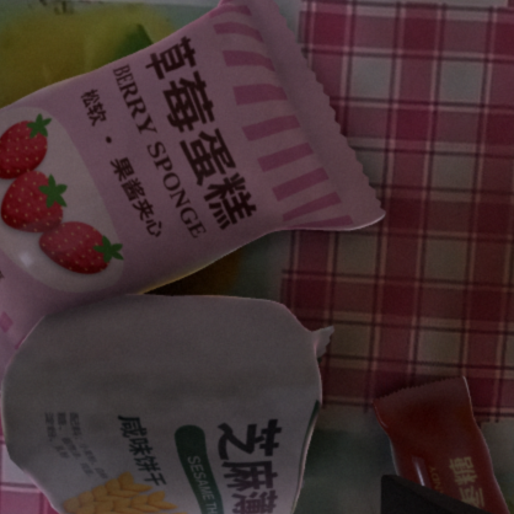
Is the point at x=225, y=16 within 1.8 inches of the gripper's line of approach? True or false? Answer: False
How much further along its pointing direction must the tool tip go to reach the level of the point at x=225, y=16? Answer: Approximately 9 millimeters.
